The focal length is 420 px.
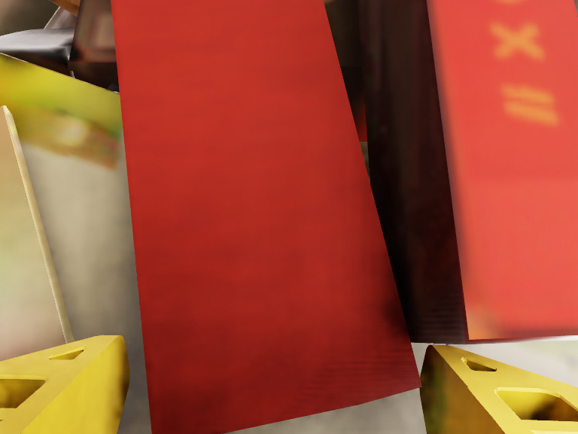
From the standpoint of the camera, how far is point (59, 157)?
0.402ft

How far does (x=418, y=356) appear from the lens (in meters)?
0.11

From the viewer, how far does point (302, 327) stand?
0.08m

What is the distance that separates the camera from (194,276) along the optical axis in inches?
3.37

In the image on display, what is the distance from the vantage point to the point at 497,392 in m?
0.07

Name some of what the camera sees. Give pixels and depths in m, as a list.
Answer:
- long red box [299,230]: 0.089 m

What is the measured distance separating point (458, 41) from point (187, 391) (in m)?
0.08

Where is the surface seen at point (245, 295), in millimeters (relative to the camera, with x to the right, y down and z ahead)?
(-9, 16, 85)

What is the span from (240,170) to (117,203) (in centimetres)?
4.8

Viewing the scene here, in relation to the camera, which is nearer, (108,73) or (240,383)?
(240,383)

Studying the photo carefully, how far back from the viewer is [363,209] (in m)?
0.09

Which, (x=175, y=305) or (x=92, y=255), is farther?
(x=92, y=255)

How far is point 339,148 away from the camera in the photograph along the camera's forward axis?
0.309ft

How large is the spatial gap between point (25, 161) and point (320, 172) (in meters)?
0.09

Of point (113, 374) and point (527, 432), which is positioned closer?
point (527, 432)

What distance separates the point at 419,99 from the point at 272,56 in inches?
1.49

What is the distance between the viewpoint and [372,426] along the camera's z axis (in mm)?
106

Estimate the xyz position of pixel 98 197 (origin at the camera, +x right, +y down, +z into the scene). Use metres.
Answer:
(-0.054, -0.006, 0.120)
